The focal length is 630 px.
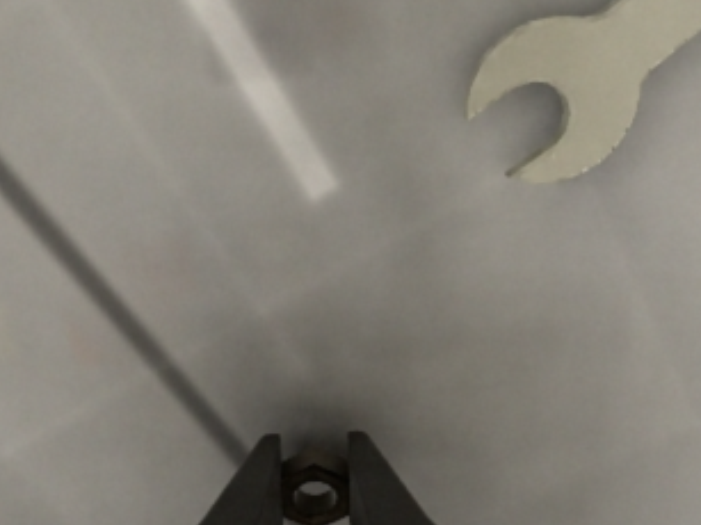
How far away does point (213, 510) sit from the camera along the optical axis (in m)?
0.08

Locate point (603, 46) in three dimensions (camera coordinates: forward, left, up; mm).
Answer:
(89, -35, 30)

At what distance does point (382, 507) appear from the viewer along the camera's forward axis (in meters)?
0.08

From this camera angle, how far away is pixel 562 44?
0.291ft

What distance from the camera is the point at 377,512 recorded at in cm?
7.8

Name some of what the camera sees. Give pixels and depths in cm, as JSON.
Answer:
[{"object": "dark metal nut", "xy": [332, 503], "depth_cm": 11.0}]

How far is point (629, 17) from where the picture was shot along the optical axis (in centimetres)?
8.8

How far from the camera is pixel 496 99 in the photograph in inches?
3.60

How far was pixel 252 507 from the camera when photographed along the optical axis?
80mm

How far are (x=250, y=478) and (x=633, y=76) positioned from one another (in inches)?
3.12

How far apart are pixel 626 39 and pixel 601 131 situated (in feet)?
0.04

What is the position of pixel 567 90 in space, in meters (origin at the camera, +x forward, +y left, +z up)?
(0.091, -0.031, 0.025)

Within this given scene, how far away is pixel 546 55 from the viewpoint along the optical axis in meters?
0.09

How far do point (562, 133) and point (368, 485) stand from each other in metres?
0.06
